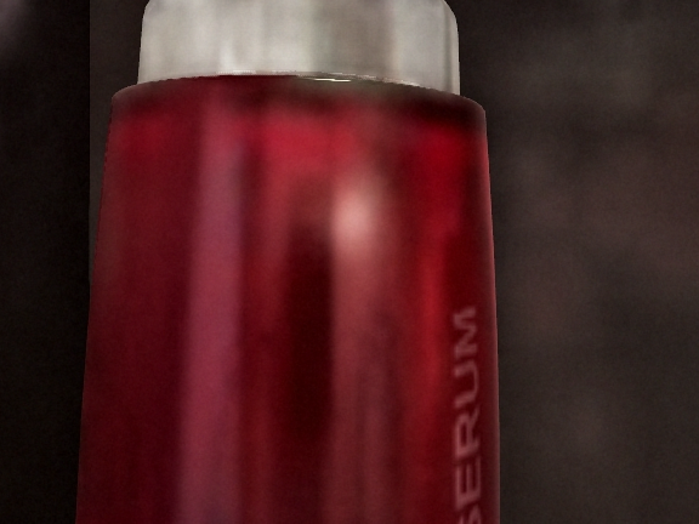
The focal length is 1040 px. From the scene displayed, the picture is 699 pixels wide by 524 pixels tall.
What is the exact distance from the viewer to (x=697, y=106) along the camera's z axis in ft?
0.40

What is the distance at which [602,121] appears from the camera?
12.5 centimetres

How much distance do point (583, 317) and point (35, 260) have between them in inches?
2.64

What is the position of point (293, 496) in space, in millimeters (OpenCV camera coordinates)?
(-4, 16, 72)

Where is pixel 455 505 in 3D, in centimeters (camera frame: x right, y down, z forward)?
(0.8, 1.8, 7.8)

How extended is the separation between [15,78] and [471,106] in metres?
0.06

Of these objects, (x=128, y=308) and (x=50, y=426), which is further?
(x=50, y=426)

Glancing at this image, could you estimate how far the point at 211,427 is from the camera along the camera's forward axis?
0.240ft

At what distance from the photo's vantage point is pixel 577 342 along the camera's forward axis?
127 millimetres

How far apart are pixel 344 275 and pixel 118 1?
3.13 inches

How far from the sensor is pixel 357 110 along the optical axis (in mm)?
75

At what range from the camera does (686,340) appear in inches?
4.88

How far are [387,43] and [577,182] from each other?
54mm

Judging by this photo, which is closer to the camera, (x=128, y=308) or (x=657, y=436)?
(x=128, y=308)

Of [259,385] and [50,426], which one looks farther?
[50,426]

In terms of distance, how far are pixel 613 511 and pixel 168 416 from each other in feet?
0.23

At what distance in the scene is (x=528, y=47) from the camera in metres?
0.13

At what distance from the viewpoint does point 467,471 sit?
79 mm

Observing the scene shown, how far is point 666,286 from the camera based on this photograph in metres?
0.12

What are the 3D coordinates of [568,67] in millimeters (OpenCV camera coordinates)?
(26, -23, 125)

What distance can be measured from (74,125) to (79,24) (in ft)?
0.04
